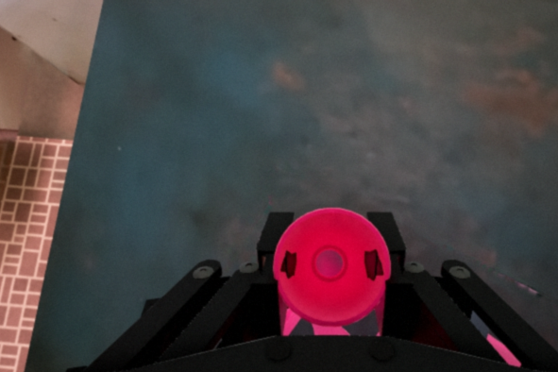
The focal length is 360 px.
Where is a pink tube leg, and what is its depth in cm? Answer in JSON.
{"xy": [328, 300], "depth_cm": 11.4}
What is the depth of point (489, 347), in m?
0.063
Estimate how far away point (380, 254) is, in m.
0.083
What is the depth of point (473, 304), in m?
0.074
